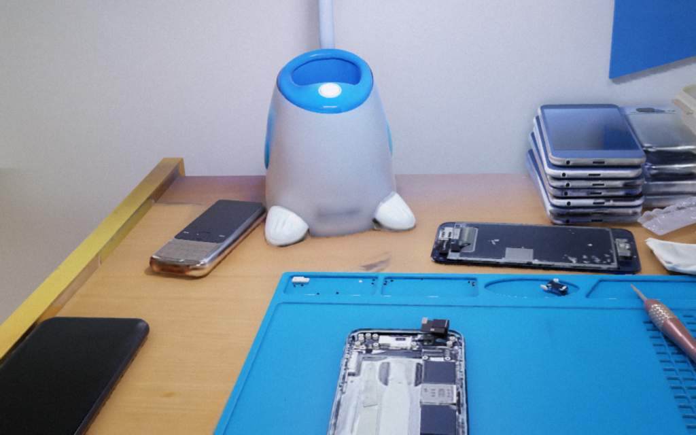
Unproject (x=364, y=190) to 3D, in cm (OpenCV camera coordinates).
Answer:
(1.2, -2.0, 57.6)

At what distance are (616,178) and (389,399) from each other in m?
0.262

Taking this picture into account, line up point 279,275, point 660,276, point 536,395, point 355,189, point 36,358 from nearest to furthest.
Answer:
point 536,395, point 36,358, point 660,276, point 279,275, point 355,189

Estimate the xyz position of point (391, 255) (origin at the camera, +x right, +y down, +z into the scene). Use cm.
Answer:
(3.1, 2.6, 55.2)

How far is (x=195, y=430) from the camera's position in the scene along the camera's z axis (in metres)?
0.389

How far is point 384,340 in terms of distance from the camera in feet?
1.451

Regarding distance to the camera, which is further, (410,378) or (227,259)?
(227,259)

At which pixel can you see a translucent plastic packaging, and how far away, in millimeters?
(657, 217), 551 millimeters

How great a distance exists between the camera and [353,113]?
0.560 m

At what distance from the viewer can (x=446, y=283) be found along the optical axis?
50.9cm

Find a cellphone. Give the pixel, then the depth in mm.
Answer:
(612, 132), 600 mm

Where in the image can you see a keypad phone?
[198, 236]

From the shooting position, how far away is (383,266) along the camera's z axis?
1.765 feet

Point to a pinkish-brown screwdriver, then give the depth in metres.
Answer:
(673, 327), 0.426 metres

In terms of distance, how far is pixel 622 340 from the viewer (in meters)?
0.436

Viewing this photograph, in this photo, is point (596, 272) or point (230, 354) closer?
point (230, 354)

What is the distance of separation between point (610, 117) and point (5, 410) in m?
0.485

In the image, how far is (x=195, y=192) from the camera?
0.684 m

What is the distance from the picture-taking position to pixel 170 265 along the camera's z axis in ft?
1.764

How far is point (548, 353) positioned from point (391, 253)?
15.6cm

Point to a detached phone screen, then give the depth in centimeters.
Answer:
(543, 245), 54.4 centimeters

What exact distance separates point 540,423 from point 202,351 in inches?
7.60
